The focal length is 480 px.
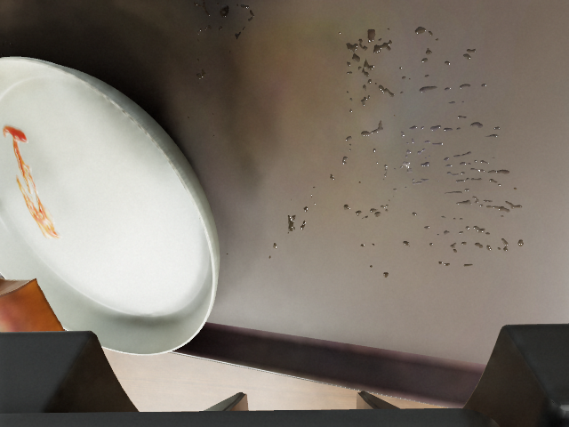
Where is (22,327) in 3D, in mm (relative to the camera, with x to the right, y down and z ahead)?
(-99, 43, 183)

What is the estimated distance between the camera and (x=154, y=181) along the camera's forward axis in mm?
254

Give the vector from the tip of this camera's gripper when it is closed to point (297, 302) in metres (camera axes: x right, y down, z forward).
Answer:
(0.001, -0.013, 0.106)

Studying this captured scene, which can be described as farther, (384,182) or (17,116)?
(17,116)

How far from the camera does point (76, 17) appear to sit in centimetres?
22.8

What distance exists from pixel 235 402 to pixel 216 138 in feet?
0.432

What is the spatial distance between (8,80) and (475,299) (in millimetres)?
260

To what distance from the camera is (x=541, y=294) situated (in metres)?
0.204

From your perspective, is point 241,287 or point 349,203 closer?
point 349,203

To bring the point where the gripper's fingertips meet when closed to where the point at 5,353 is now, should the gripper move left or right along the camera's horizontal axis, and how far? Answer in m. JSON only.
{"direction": "left", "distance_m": 0.034}

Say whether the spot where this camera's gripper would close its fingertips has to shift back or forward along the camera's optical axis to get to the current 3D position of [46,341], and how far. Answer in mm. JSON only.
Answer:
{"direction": "back", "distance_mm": 105}

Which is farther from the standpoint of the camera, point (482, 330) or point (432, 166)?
point (482, 330)

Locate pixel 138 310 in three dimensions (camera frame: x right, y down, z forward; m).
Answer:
(-0.095, 0.063, 0.316)

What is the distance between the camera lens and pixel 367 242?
0.225 meters

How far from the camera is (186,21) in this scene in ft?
0.679

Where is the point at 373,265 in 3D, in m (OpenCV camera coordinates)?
(0.042, 0.025, 0.230)

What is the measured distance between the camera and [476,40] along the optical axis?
0.167 m

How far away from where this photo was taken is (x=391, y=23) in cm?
17.5

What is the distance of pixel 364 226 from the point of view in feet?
0.728

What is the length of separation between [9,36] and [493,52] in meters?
0.233

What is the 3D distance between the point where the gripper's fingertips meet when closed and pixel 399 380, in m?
0.107

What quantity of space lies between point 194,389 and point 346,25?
272 millimetres

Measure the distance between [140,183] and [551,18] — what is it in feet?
0.653

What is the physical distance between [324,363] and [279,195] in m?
0.099

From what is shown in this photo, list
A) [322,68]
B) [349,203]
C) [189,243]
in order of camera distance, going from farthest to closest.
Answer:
[189,243]
[349,203]
[322,68]

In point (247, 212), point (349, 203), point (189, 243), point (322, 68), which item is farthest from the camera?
point (189, 243)

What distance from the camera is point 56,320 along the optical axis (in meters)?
0.195
